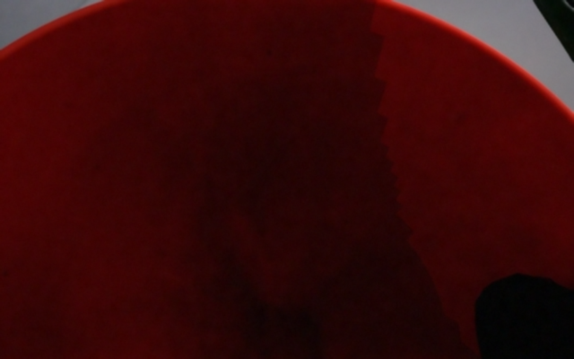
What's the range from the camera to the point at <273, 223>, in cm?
About 13.8 cm.
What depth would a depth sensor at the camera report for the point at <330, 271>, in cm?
About 14.5 cm.
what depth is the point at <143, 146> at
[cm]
About 9.9 cm.
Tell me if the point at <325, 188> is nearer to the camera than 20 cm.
Yes.
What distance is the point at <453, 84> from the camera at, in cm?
About 7.1 cm.
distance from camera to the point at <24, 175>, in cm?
About 8.1 cm.
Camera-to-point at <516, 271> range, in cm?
About 8.7 cm.
